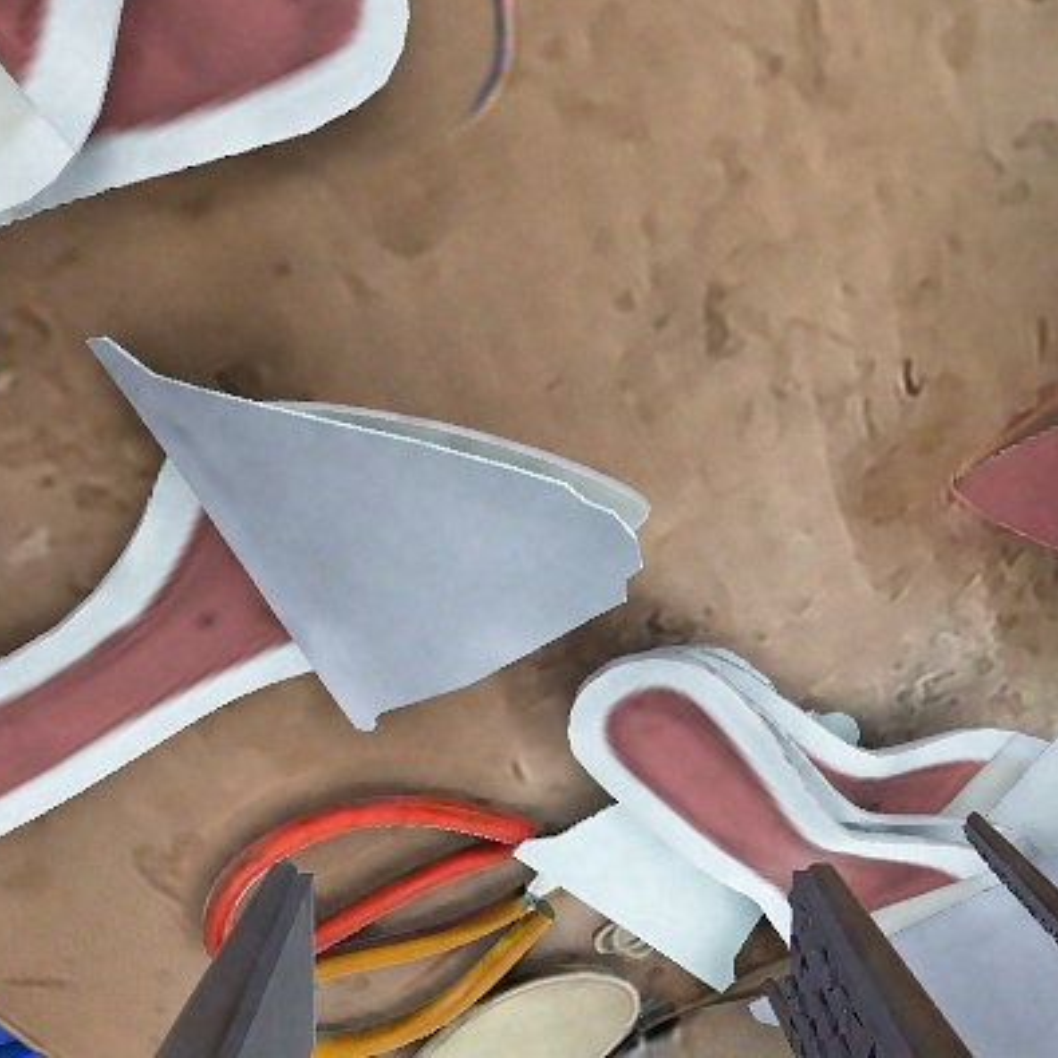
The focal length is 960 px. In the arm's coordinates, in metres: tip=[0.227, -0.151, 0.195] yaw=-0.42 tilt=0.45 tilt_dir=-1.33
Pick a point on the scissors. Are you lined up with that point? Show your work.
Scissors: at (427, 812)
Spot straight below the gripper: (413, 570)
Gap right in the picture ≈ 0.006 m
Gap up in the picture ≈ -0.112 m
Picture right, in the arm's axes = (cos(yaw), sin(yaw)) = (cos(-0.42), sin(-0.42)) = (0.913, -0.408)
Picture up, in the arm's axes = (-sin(yaw), cos(yaw)) = (0.408, 0.913)
Move = gap right × picture right + gap up × picture up = 0.006 × (0.913, -0.408) + (-0.112) × (0.408, 0.913) = (-0.040, -0.105) m
New position = tip + move = (0.227, -0.151) + (-0.040, -0.105) = (0.187, -0.256) m
Length of the move = √((-0.040)² + (-0.105)²) = 0.112 m
Lined up (within 0.02 m)? 0.112 ≥ 0.02, so no
